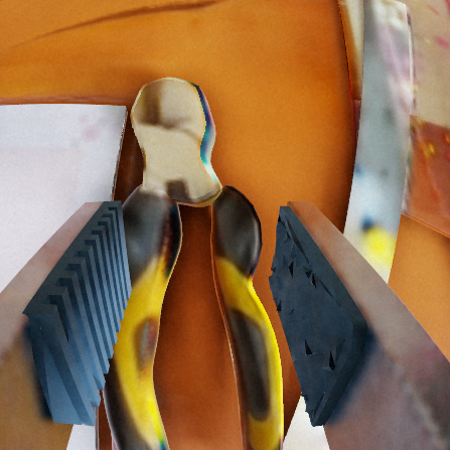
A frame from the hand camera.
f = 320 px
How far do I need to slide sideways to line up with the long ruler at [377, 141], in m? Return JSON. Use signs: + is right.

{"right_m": 0.071}

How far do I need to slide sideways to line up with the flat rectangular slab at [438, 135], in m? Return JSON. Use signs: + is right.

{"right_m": 0.108}

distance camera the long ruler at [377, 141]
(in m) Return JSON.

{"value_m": 0.111}

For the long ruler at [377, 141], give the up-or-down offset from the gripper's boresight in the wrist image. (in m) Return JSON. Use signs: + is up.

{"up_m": 0.022}

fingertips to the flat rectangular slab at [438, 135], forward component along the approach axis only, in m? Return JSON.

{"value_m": 0.056}

